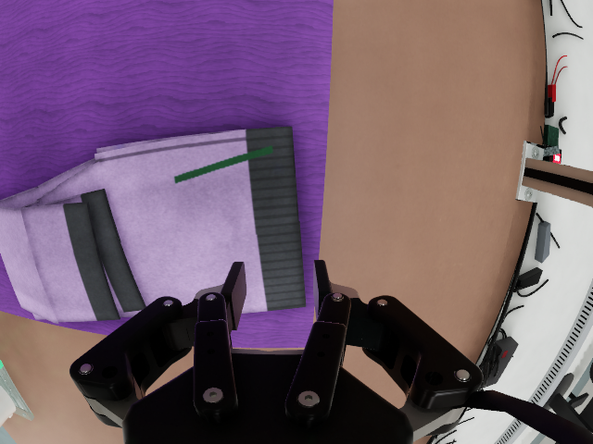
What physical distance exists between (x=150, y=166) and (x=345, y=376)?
0.185m

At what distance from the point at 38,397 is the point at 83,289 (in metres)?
0.505

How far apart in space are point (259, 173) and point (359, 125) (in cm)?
13.9

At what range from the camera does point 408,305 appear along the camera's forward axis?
0.355m

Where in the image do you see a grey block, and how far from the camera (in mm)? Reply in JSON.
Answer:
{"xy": [541, 253], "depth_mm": 357}

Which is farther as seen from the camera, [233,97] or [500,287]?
[500,287]

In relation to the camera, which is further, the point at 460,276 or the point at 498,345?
the point at 498,345

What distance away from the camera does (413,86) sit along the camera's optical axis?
0.277m

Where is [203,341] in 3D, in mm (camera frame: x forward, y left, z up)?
(87, 30, -39)

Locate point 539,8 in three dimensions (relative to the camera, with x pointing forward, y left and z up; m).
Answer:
(0.248, -0.369, 0.324)

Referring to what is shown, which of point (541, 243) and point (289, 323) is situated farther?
point (541, 243)

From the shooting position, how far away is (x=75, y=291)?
0.198 meters

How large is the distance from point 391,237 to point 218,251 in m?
0.201

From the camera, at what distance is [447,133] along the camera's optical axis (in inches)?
11.61

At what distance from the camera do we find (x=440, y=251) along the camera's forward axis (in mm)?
337

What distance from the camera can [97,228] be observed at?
7.67 inches

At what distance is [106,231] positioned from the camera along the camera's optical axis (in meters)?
0.196

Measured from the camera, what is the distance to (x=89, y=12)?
6.06 inches
